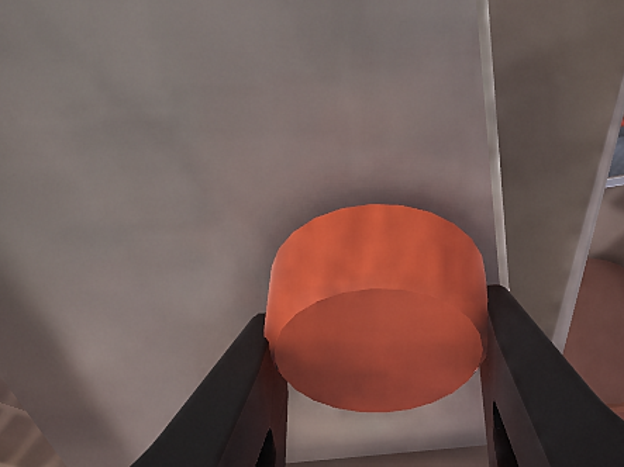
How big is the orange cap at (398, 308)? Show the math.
Physical span ≈ 2.6 cm
Opposite edges: (266, 308), (487, 308)
Apparent span = 487 − 266 = 221 px
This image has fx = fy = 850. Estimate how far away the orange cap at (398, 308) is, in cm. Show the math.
Distance = focal length × physical span ÷ apparent span = 850 × 2.6 ÷ 221 = 10.0 cm
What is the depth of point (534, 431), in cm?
7.7
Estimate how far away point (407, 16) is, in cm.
9.5
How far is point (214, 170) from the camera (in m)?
0.108
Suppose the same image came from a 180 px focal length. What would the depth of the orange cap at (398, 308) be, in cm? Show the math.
Distance = focal length × physical span ÷ apparent span = 180 × 2.6 ÷ 221 = 2.1 cm
